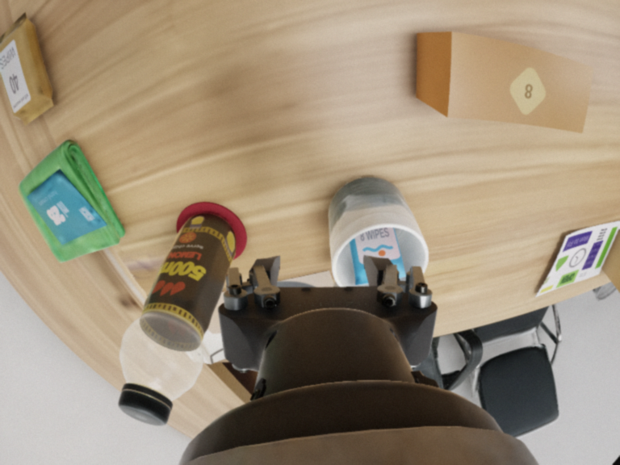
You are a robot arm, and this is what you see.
- the plastic bottle at 177,333 z distance from camera: 20.3 cm
- proximity winner the office chair at 475,358 vs pixel 357,216: Pixel 357,216
- the flat blue rectangle at 56,199 observed depth: 28.7 cm
